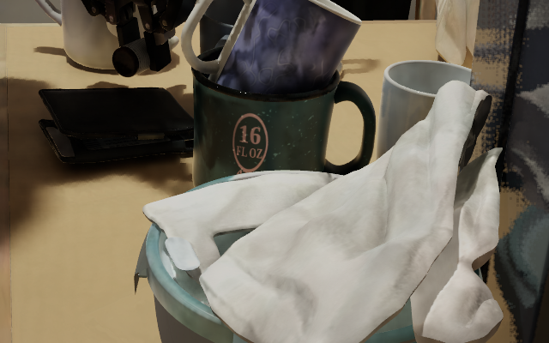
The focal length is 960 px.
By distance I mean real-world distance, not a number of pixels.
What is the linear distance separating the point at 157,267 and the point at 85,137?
283 mm

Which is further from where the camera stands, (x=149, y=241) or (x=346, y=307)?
(x=149, y=241)

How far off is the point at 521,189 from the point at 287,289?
0.115m

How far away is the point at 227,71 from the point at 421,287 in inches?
11.79

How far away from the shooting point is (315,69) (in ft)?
2.072

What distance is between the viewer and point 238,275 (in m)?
0.419

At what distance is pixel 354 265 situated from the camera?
37.0cm

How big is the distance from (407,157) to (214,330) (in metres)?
0.113

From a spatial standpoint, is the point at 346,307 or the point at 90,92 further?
the point at 90,92

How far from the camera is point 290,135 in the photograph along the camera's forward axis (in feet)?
2.079

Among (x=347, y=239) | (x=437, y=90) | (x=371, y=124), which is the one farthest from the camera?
(x=437, y=90)

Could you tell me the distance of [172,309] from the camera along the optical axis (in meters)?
0.421

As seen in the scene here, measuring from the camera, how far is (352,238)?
0.401 meters

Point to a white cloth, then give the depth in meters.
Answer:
[340, 266], 0.378 meters

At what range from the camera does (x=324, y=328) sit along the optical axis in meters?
0.341

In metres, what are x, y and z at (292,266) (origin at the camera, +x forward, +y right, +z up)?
(0.404, 0.007, -0.040)

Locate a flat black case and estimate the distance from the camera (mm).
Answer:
[159, 106], 754 mm

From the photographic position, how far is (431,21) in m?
1.107

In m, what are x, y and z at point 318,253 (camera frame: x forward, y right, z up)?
(0.401, 0.019, -0.034)
